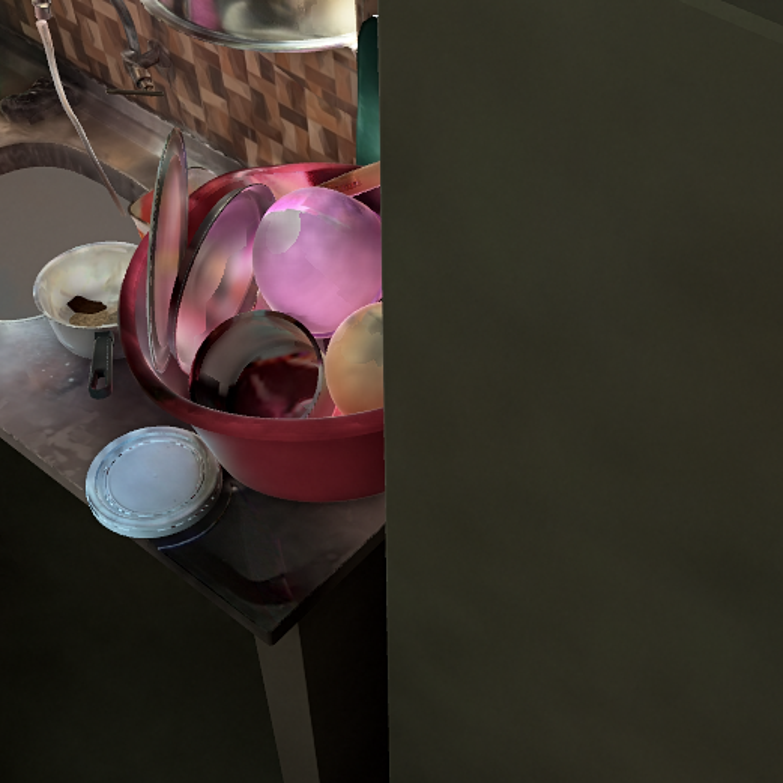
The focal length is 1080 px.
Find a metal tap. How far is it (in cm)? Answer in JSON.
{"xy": [140, 60], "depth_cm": 157.0}
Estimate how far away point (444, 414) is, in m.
0.905
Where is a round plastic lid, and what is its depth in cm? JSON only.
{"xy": [179, 480], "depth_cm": 128.5}
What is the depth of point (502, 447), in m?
0.881
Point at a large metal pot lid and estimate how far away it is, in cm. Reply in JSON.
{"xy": [164, 211], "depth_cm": 115.1}
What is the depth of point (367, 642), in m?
1.469
